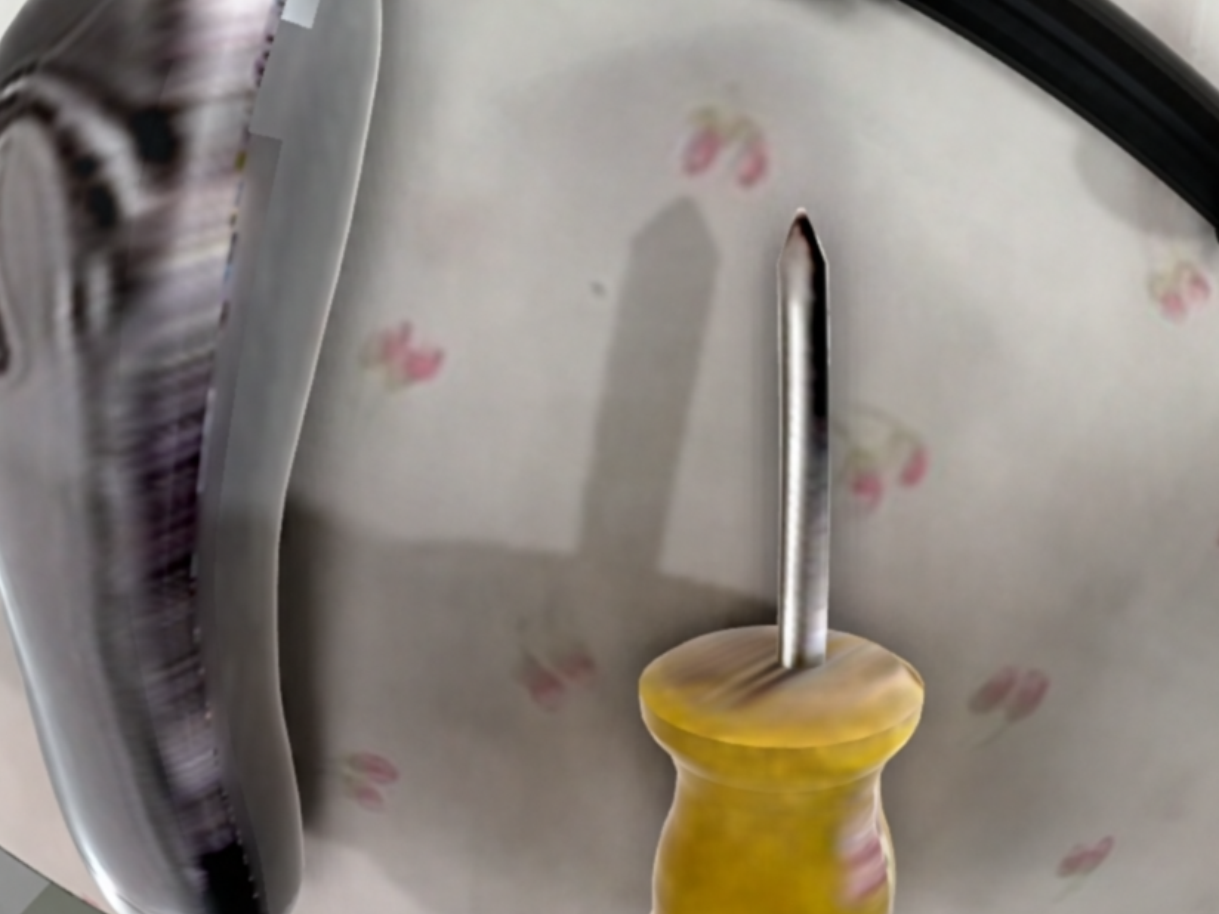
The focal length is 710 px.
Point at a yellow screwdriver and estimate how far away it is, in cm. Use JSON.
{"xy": [806, 907], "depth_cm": 5.5}
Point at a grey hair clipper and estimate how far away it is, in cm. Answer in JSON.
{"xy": [80, 318], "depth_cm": 3.4}
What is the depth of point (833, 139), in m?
0.063
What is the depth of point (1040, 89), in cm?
6.1
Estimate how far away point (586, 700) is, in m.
0.078
